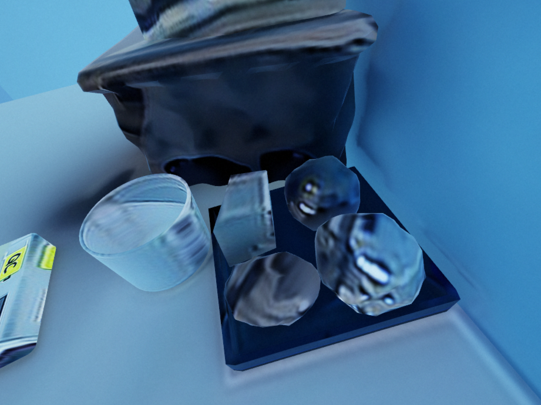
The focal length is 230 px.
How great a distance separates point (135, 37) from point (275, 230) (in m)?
0.223

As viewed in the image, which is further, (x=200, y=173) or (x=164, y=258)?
(x=200, y=173)

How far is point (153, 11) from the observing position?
0.150 meters

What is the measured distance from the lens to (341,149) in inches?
6.65

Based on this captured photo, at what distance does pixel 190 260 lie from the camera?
5.63 inches

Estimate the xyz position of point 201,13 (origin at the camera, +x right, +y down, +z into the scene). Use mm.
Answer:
(-39, -106, 131)

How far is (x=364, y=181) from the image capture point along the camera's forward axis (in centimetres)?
17.1

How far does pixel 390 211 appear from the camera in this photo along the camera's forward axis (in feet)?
0.488

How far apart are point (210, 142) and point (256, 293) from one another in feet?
0.375

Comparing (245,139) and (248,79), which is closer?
(248,79)

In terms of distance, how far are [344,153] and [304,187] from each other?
0.236 feet

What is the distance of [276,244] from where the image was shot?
158 mm

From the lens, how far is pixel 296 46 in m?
0.113

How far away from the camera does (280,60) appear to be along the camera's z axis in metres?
0.118

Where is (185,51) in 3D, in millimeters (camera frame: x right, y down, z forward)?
(-46, -82, 126)

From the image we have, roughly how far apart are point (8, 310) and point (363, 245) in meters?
0.202

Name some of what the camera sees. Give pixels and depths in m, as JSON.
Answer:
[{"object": "small translucent box", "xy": [241, 204], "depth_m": 0.129}, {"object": "translucent cup", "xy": [162, 215], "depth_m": 0.182}]

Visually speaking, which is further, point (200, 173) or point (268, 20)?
point (200, 173)
